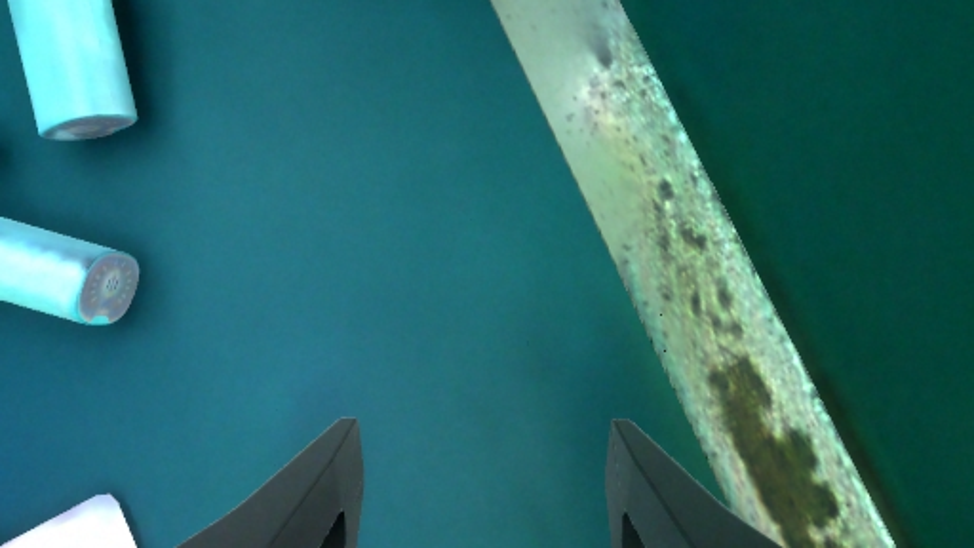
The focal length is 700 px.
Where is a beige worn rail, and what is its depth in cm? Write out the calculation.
Pixel: (737, 370)
Edge pixels: (633, 303), (743, 248)
Size in the image = √((743 - 633)² + (303 - 248)²) = 123 px
Physical size ≈ 3.7 cm
Depth = focal length × physical size / size in the image = 700 × 3.7 / 123 = 21.1 cm
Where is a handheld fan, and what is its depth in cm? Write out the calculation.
Pixel: (42, 269)
Edge pixels: (51, 313), (72, 237)
Size in the image = √((72 - 51)² + (313 - 237)²) = 79 px
Physical size ≈ 2.2 cm
Depth = focal length × physical size / size in the image = 700 × 2.2 / 79 = 19.5 cm
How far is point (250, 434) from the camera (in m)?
0.212
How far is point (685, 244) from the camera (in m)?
0.208
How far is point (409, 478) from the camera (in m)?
0.207
